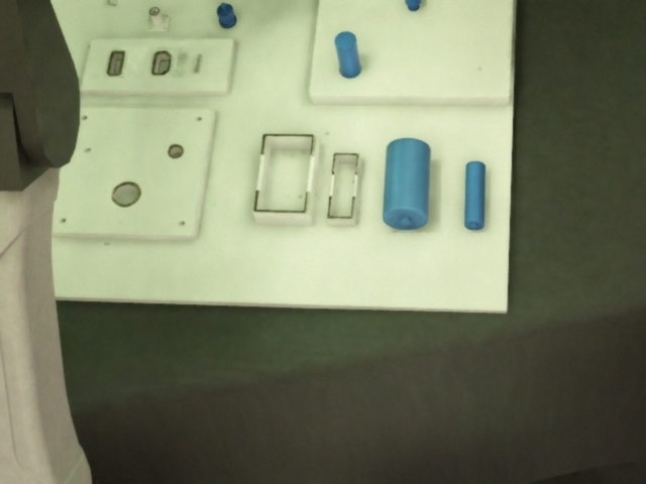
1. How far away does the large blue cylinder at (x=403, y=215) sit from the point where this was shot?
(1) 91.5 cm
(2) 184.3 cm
(1) 91.5 cm
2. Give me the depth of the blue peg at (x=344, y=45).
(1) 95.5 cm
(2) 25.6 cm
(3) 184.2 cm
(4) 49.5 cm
(1) 95.5 cm
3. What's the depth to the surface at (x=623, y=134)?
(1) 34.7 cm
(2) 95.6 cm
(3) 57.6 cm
(2) 95.6 cm
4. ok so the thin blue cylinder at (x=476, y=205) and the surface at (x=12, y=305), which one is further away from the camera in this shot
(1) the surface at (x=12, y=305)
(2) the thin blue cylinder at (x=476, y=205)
(2) the thin blue cylinder at (x=476, y=205)
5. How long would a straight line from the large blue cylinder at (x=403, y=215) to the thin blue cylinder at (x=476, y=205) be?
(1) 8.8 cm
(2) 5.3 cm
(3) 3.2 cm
(2) 5.3 cm
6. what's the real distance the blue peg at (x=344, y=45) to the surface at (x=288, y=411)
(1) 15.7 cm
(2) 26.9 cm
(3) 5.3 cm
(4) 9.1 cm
(2) 26.9 cm
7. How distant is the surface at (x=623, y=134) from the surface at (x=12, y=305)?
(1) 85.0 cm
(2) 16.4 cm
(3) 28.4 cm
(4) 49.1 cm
(4) 49.1 cm
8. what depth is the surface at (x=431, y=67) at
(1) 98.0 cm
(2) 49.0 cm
(1) 98.0 cm
